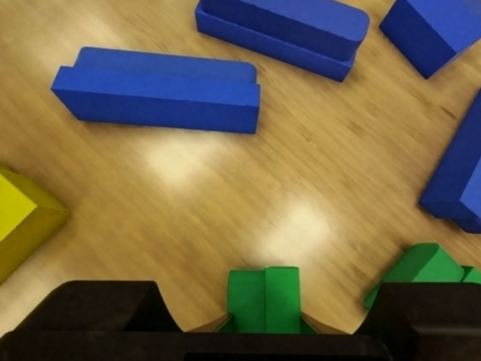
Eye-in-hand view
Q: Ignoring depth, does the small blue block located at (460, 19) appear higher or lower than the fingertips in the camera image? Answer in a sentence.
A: The small blue block located at (460, 19) is higher in the camera image.
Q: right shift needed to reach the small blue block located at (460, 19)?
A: yes
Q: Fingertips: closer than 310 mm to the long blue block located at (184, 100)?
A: yes
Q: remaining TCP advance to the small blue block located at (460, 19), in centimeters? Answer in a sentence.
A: Looking down the gripper's axis, the fingertips are behind the small blue block located at (460, 19) by 12.9 cm.
